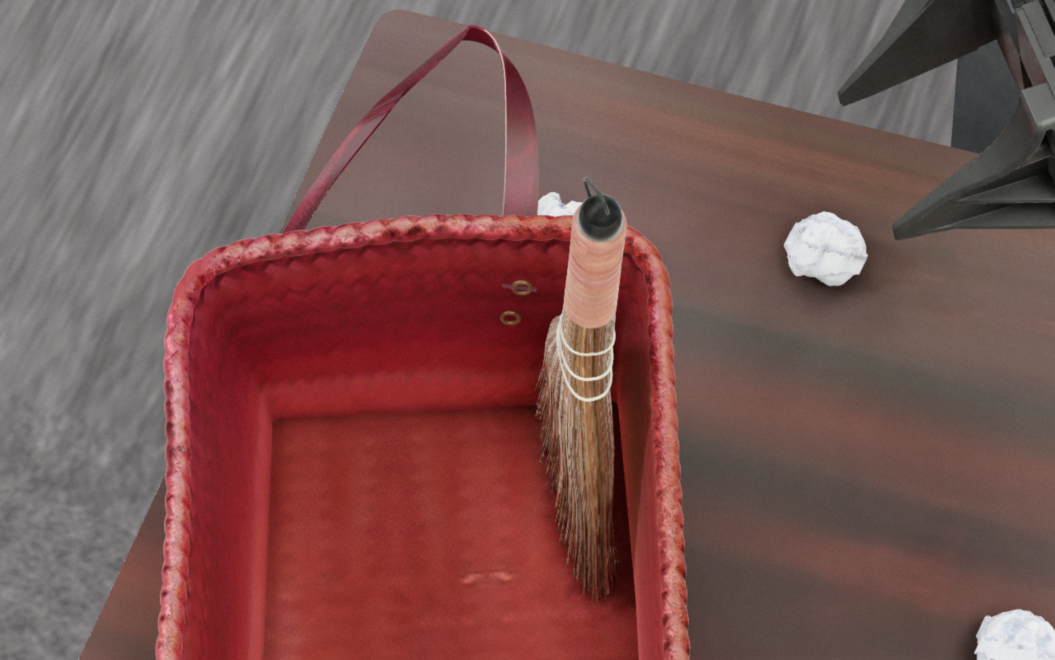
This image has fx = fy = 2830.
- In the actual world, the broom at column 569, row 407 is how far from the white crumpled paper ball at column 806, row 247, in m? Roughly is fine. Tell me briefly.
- My estimate is 0.2 meters.
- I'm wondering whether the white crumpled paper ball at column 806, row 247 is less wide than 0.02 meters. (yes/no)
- no
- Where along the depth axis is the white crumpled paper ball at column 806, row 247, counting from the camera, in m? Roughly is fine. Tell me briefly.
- Close to 1.6 meters.
